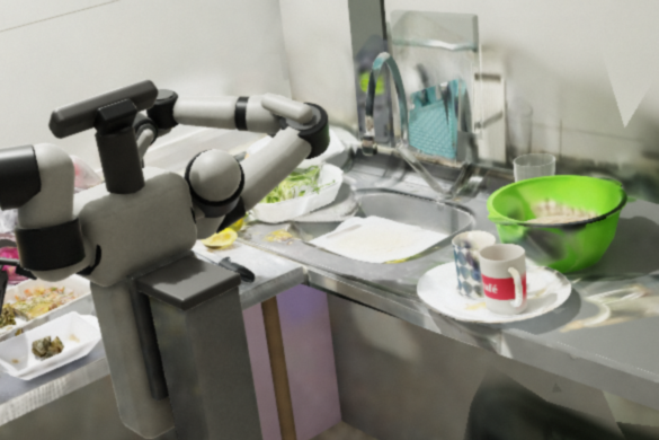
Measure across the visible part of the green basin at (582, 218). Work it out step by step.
Actual size ≈ 22.8 cm
Edges: (495, 223), (617, 223)
Size in the image = 617 - 495 = 122 px
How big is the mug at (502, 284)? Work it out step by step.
Actual size ≈ 13.1 cm
Edges: (501, 243), (504, 314)
Size in the image = sqrt((504 - 501)^2 + (314 - 243)^2) = 71 px
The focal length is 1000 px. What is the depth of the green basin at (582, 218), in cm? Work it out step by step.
Depth = focal length * actual size / size in the image = 1000 * 22.8 / 122 = 186.9 cm
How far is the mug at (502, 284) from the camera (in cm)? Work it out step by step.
Depth = focal length * actual size / size in the image = 1000 * 13.1 / 71 = 184.5 cm
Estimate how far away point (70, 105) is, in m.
1.449
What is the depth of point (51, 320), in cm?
197.1
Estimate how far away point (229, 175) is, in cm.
154.4
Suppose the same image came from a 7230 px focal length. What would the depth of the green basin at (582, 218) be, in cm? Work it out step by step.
Depth = focal length * actual size / size in the image = 7230 * 22.8 / 122 = 1351.2 cm
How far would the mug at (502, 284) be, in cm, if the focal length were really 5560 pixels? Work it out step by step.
Depth = focal length * actual size / size in the image = 5560 * 13.1 / 71 = 1025.9 cm
